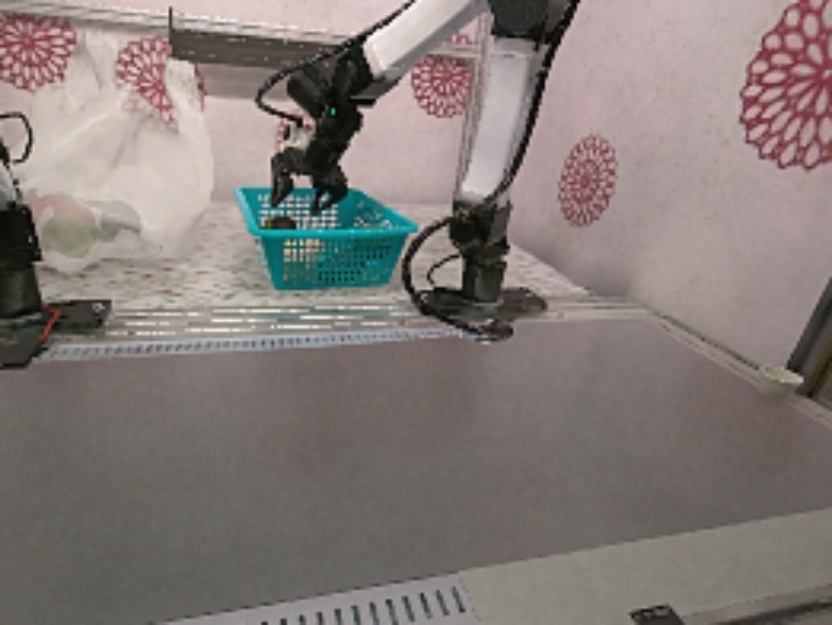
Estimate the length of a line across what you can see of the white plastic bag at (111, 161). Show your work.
Real size ≈ 36.0 cm
Edge pixels: (93, 35), (125, 257)
Apparent size = sqrt((125 - 93)^2 + (257 - 35)^2) = 224 px
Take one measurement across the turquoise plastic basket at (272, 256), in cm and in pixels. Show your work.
Real size ≈ 23.0 cm
Edge pixels: (251, 237), (404, 241)
Apparent size = sqrt((404 - 251)^2 + (241 - 237)^2) = 153 px
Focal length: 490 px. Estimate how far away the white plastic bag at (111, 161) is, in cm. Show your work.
Distance = focal length * real size / apparent size = 490 * 36.0 / 224 = 78.8 cm
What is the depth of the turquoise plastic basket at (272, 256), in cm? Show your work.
Distance = focal length * real size / apparent size = 490 * 23.0 / 153 = 73.7 cm
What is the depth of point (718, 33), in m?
0.68
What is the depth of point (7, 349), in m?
0.54
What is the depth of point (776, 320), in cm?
62.7
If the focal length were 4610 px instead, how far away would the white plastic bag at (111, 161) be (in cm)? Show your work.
Distance = focal length * real size / apparent size = 4610 * 36.0 / 224 = 740.9 cm
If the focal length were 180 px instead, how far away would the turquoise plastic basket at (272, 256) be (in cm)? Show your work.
Distance = focal length * real size / apparent size = 180 * 23.0 / 153 = 27.1 cm
